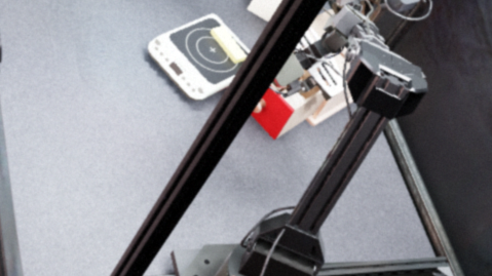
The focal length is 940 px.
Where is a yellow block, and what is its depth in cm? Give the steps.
Location: (232, 49)
Edges: (215, 27), (242, 61)
Size in pixels = sqrt((242 - 215)^2 + (61 - 27)^2) = 43 px
True size: about 8.1 cm
Depth = focal length * true size / size in pixels = 940 * 8.1 / 43 = 177.1 cm
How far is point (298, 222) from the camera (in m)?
1.27
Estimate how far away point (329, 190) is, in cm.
123.3
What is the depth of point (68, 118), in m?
1.50
